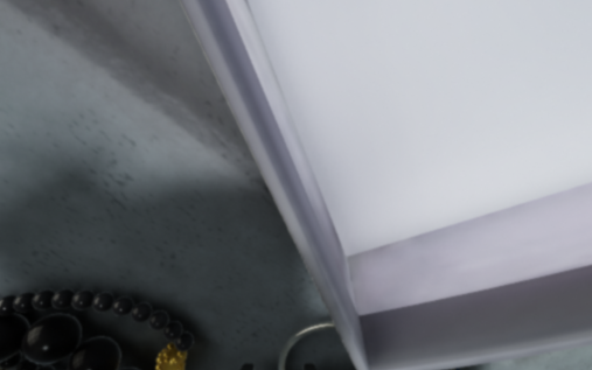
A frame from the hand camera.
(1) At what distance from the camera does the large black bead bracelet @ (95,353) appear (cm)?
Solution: 10.1
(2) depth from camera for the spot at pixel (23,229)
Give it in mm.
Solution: 93
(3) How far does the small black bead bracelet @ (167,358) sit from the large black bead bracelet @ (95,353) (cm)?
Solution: 2.3
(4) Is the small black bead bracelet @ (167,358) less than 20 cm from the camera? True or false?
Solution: true
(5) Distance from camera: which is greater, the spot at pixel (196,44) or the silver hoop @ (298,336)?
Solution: silver hoop @ (298,336)
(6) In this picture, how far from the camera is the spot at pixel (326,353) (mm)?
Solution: 116
